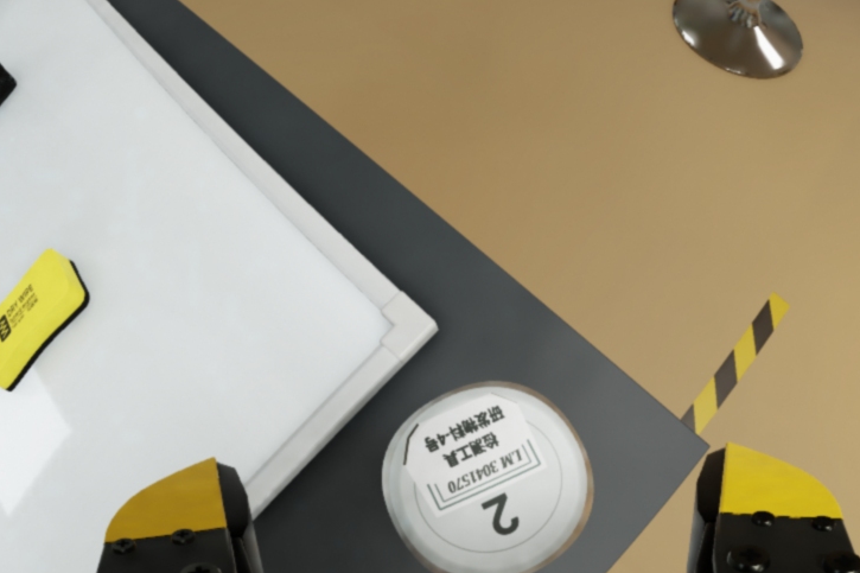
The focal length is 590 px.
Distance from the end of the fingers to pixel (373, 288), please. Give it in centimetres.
Around 24.1 centimetres, I'd say.
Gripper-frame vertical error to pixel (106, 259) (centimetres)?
The gripper should go 2.5 centimetres up.
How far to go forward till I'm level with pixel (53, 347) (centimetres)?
Estimated 24.0 centimetres.
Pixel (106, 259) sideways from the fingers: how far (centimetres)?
27.3 centimetres to the left.
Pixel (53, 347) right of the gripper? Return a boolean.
false
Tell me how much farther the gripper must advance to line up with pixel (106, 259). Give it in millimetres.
About 271 millimetres, forward only.
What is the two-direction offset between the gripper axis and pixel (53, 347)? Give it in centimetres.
The gripper should go 31.2 centimetres to the left and 3.5 centimetres down.
